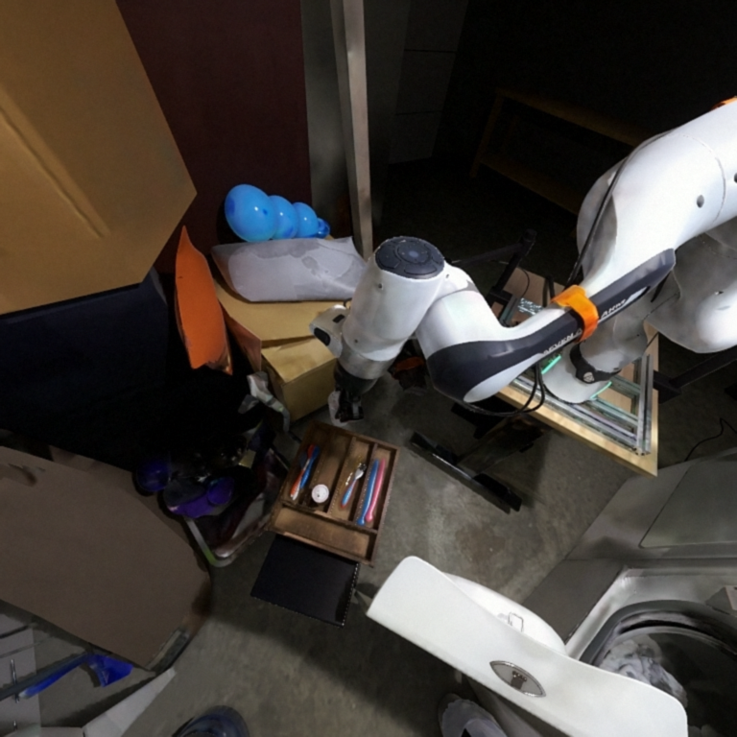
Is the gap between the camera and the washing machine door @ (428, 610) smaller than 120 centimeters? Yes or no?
yes
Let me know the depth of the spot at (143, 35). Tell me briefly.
About 58 centimeters from the camera.
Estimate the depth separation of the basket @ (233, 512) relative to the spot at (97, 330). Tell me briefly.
Around 42 centimeters, I think.
